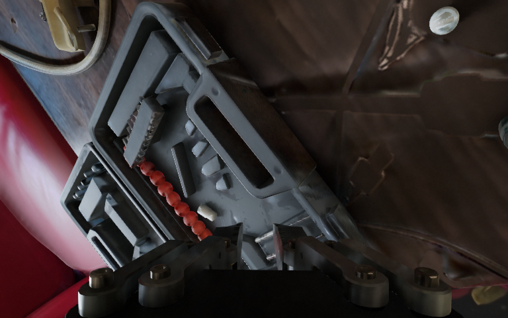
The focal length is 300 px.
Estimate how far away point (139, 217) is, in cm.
36.7
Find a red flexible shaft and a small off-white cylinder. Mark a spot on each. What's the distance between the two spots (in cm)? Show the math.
Red flexible shaft: pixel (145, 169), depth ≈ 29.0 cm
Small off-white cylinder: pixel (200, 211), depth ≈ 27.9 cm
Difference in the image plane ≈ 6.7 cm
Depth difference = 29.0 − 27.9 = 1.1 cm
Total distance = √(difference in the image plane² + depth difference²) = √(6.7² + 1.1²) = 6.8 cm
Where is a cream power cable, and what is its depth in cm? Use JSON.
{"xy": [60, 71], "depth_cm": 31.4}
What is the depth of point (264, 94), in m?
0.206
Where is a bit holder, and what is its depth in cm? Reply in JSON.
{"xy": [134, 144], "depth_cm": 26.0}
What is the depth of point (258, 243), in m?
0.267
